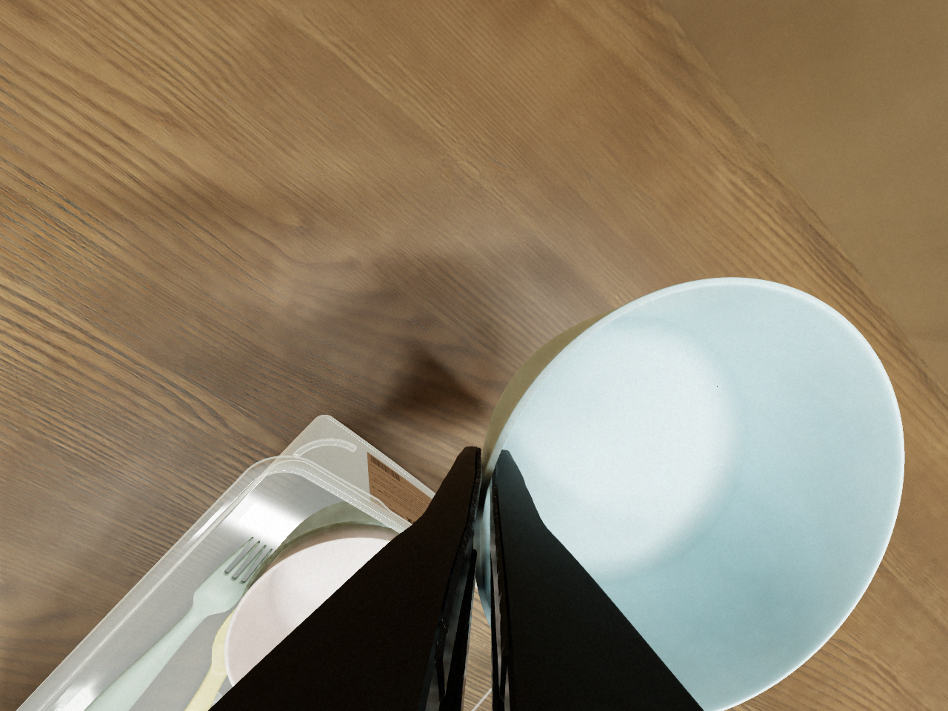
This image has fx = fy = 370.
- fingertip approach offset of the mint green fork at column 208, row 596: 49 mm.
- jaw alignment to the mint green fork at column 208, row 596: 173 mm left, 168 mm down.
